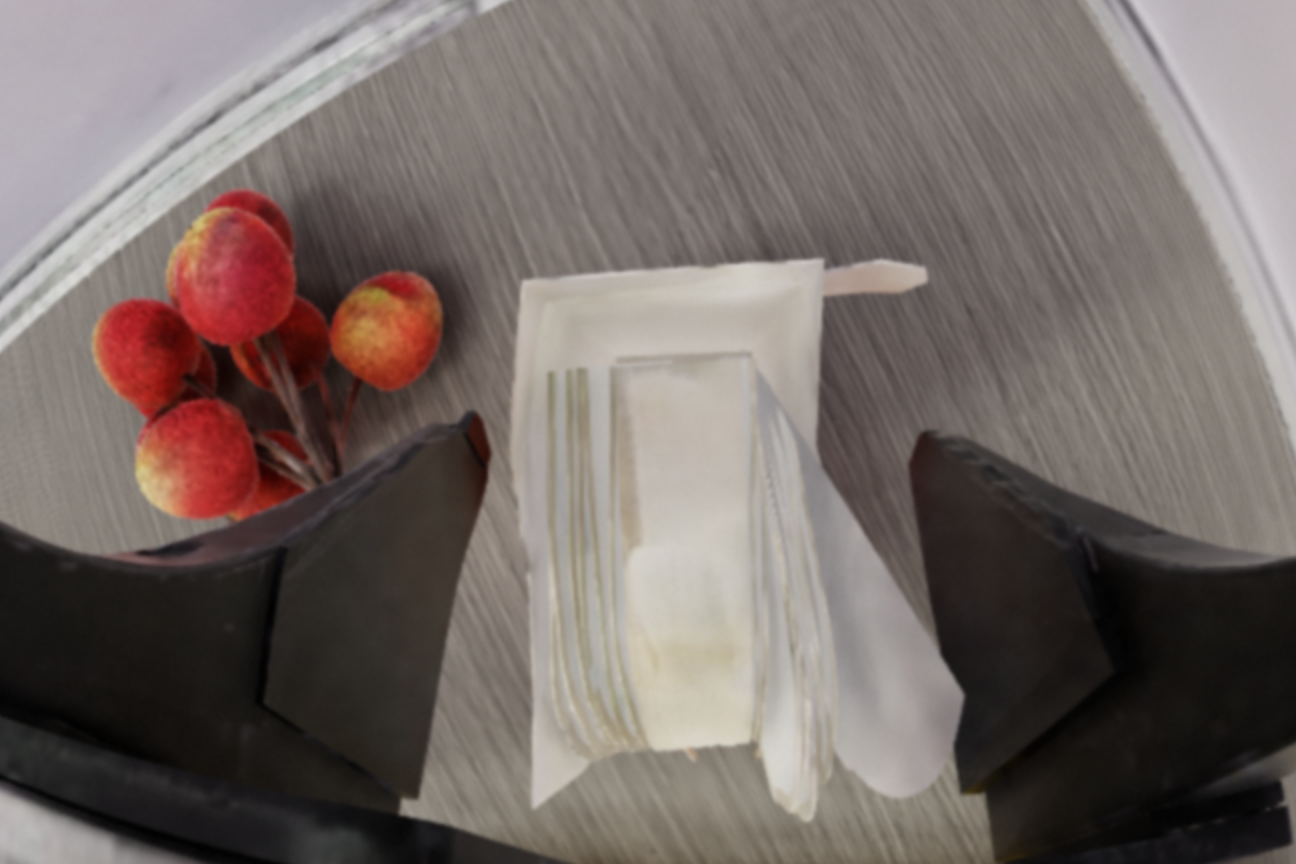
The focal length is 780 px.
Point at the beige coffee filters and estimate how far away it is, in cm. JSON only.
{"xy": [651, 573], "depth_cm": 15.4}
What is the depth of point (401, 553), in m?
0.11
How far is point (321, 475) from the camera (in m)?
0.20
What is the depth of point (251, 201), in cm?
23.0
